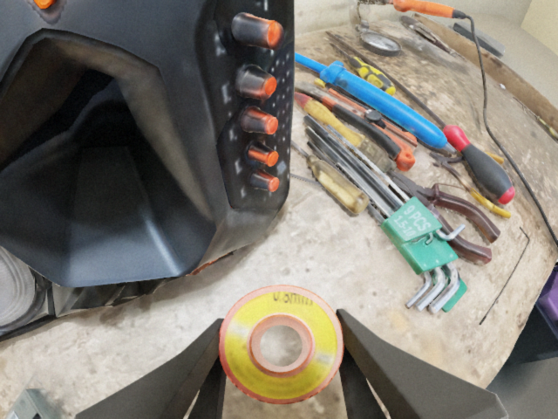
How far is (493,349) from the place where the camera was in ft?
0.564

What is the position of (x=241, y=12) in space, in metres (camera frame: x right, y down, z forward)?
(-0.013, -0.069, 0.078)

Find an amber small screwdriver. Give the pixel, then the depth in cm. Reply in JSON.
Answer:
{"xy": [345, 187], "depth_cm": 23.2}

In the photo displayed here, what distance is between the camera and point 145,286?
15.4cm

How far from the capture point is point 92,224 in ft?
0.388

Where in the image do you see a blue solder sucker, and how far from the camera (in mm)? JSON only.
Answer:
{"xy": [435, 138], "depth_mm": 264}

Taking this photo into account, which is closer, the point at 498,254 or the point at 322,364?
the point at 322,364

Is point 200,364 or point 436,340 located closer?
point 200,364

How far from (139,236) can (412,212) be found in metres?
0.205

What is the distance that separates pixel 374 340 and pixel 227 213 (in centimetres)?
9.2

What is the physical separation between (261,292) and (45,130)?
12.7cm

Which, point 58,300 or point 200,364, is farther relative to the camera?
point 58,300

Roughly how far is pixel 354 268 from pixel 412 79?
31.9 cm

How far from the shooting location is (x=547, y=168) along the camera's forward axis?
274 mm

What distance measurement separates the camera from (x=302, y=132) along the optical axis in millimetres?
294

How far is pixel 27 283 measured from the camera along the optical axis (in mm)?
129

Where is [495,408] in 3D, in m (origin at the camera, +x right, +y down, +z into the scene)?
(0.042, 0.039, 0.031)

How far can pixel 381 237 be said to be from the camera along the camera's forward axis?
23.0 centimetres

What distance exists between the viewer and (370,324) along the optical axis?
19.3 cm
